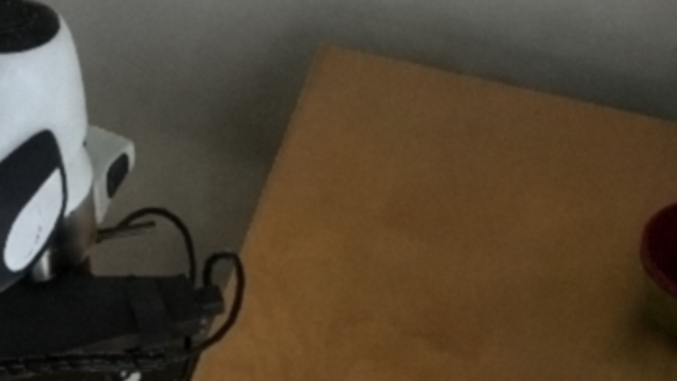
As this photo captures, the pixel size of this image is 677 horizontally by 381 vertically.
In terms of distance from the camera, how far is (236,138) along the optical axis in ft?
10.33

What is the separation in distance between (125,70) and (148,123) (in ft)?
0.18

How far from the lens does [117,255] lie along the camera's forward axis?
3265 mm

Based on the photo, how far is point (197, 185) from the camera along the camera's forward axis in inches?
125.67

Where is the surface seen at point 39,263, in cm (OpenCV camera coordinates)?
(-17.9, 4.4, 224.9)

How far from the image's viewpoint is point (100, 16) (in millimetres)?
3104

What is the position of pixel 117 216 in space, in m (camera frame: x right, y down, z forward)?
(-0.191, 0.023, 3.237)

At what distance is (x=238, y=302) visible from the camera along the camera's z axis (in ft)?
7.33

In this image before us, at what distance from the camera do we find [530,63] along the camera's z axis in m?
3.02

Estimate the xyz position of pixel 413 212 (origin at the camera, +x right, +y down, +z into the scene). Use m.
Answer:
(0.056, 0.017, 2.802)

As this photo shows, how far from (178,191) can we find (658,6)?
48.3 centimetres

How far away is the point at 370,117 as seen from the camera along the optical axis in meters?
2.88

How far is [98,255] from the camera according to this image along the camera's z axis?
10.731ft

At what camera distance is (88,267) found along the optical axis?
2.30m
